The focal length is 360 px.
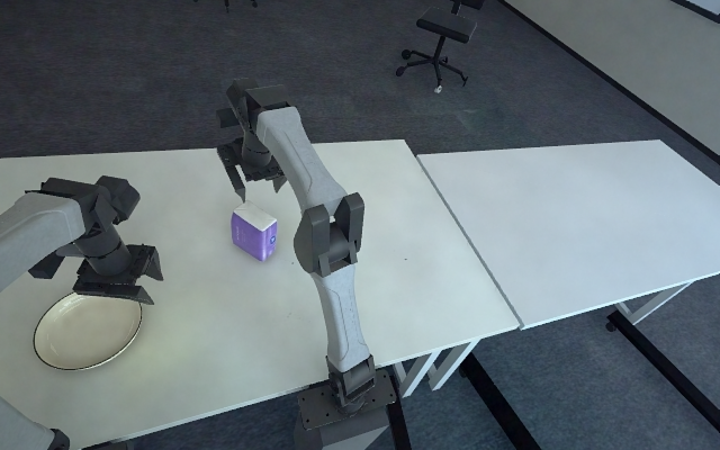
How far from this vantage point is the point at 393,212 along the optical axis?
114.4 centimetres

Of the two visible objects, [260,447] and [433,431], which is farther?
[433,431]

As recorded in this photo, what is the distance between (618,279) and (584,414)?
0.880 meters

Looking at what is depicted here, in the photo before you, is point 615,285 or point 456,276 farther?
point 615,285

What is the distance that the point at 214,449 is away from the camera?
1.290 metres

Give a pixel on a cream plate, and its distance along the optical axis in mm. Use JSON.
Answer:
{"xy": [69, 344], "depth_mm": 716}

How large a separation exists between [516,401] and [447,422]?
1.176 ft

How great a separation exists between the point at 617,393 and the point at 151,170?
218.2cm

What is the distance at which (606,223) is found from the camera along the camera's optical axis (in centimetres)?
129.7

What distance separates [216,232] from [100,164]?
419mm

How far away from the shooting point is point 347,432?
2.350 ft

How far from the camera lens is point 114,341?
2.413 feet

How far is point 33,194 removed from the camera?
0.464 m

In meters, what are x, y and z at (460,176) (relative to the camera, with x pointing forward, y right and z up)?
(1.316, 0.365, 0.178)

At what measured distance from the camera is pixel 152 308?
801 millimetres

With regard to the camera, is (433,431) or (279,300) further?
(433,431)

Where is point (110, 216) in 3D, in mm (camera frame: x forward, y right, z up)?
(539, -370, 13)

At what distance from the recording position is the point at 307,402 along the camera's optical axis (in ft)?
2.387
